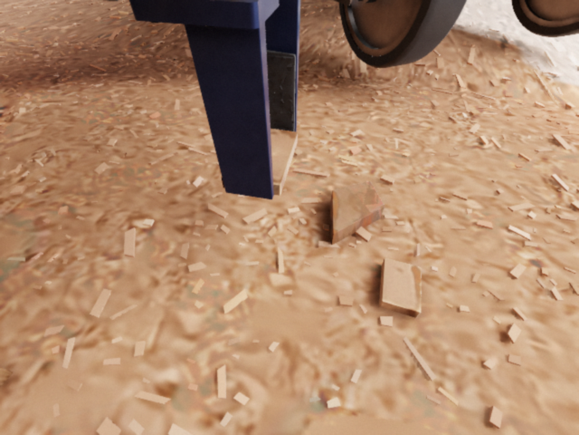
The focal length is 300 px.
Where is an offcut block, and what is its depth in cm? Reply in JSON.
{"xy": [346, 212], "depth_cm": 22.0}
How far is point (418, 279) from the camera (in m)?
0.19
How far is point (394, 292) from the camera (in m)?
0.18
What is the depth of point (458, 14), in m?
0.29
